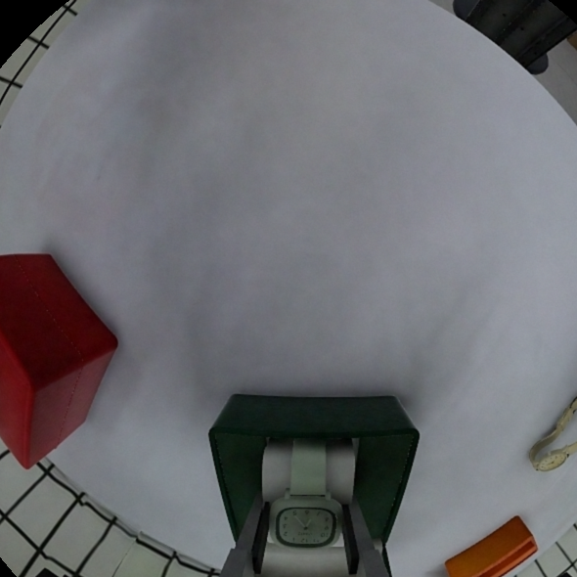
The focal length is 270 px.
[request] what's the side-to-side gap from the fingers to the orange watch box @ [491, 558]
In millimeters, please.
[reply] Right 206 millimeters.
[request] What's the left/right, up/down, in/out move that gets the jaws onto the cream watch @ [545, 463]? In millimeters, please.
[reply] Right 205 millimeters, then down 32 millimeters, then forward 30 millimeters.
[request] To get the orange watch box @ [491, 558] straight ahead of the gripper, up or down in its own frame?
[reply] Down.
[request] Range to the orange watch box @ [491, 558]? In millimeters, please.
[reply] 163 millimeters.
